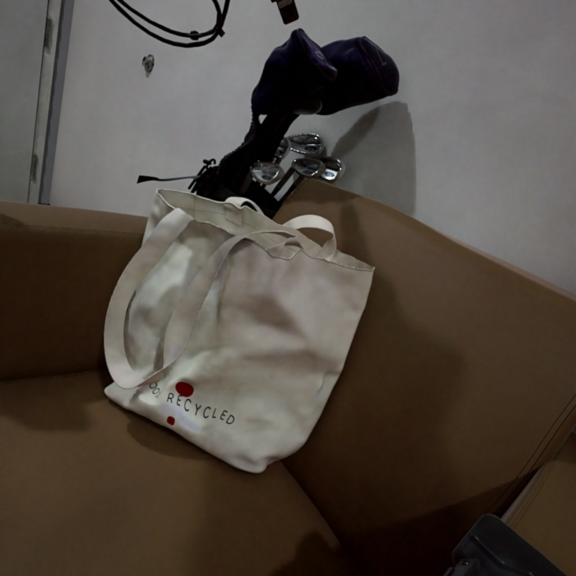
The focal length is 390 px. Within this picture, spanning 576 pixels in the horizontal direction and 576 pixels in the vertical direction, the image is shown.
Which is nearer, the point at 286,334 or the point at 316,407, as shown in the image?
the point at 286,334

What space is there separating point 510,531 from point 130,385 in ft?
1.45

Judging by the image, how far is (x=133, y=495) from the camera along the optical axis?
18.06 inches

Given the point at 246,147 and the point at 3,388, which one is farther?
the point at 246,147

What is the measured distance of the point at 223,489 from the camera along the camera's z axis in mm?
510

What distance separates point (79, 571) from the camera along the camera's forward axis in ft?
1.22

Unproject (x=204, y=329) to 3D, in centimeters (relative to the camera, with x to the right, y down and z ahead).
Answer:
(-11.6, 5.8, 54.0)

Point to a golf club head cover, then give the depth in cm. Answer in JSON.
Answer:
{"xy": [298, 71], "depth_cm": 61.2}

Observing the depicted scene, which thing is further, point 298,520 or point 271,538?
point 298,520

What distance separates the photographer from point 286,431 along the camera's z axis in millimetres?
558

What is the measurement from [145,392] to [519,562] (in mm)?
480

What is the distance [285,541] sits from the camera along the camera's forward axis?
486 millimetres

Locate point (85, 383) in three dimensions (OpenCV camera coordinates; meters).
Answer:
(-0.318, 0.151, 0.612)

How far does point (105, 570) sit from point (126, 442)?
0.17m

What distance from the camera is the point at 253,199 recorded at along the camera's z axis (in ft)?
3.02

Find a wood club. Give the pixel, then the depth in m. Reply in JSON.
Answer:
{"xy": [302, 104], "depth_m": 0.676}

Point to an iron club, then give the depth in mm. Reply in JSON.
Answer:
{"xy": [310, 171], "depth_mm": 784}

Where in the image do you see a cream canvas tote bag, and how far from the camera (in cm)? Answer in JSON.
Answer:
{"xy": [266, 289], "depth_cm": 47.2}

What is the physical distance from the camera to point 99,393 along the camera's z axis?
1.973 feet

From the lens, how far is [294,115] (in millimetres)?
761

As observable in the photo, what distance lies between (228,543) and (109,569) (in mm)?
128
